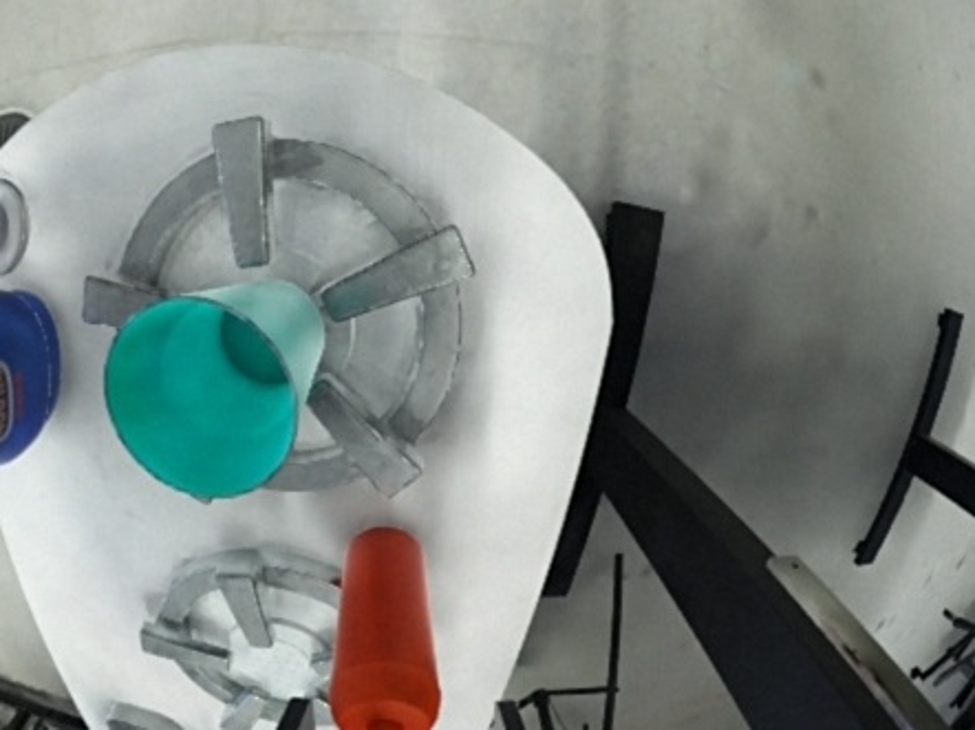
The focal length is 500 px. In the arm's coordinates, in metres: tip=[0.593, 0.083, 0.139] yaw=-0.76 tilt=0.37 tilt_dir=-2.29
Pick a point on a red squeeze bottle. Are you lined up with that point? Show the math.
Red squeeze bottle: pixel (382, 609)
Going straight down, the gripper lands at: (403, 570)
Offset right in the picture ≈ -0.006 m
Offset up in the picture ≈ 0.028 m, ignoring height (the point only appears below the landing spot because of the viewpoint)
Picture right, in the arm's axes = (cos(yaw), sin(yaw)) = (cos(-0.76), sin(-0.76)) = (0.725, -0.689)
Picture up, in the arm's axes = (-sin(yaw), cos(yaw)) = (0.689, 0.725)
Move = offset right × picture right + offset up × picture up = -0.006 × (0.725, -0.689) + 0.028 × (0.689, 0.725) = (0.015, 0.024) m
Target = tip + move = (0.593, 0.083) + (0.015, 0.024) = (0.608, 0.107) m
Distance to move = √(0.015² + 0.024²) = 0.028 m
Lined up (within 0.02 m)? 0.028 ≥ 0.02, so no
